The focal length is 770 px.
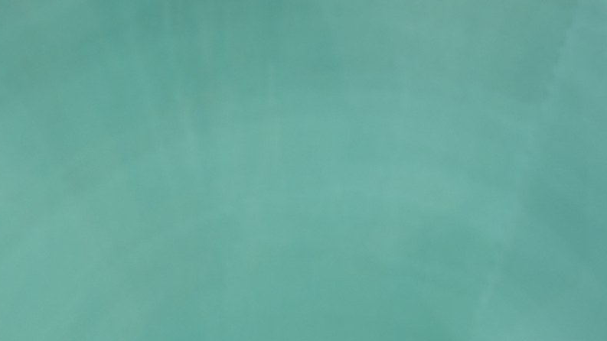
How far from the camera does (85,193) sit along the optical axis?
0.262 ft

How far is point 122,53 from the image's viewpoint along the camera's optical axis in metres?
0.073

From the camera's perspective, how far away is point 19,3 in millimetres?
63

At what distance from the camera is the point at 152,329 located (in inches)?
4.00

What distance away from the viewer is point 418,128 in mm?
85

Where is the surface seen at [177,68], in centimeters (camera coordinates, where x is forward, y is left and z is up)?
(7.7, 1.2, 1.0)

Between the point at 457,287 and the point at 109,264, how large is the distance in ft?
0.147

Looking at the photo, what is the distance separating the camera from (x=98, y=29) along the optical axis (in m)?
0.069

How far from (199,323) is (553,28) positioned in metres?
0.064

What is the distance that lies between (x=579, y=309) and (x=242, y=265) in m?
0.043

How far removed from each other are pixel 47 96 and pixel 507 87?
44 millimetres

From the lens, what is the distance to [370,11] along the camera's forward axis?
0.246ft

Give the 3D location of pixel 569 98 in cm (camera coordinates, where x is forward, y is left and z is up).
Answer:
(7.2, -2.5, 0.7)

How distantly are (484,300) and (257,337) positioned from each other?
0.036 metres

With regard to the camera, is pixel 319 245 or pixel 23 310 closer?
pixel 23 310

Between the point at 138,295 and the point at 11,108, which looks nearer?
the point at 11,108

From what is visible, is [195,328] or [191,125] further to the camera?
[195,328]

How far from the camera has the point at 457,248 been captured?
0.096 meters

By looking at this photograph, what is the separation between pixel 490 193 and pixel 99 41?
4.5 cm

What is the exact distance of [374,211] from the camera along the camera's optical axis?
0.096 metres

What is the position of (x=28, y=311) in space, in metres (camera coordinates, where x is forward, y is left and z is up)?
(0.081, 0.028, -0.015)
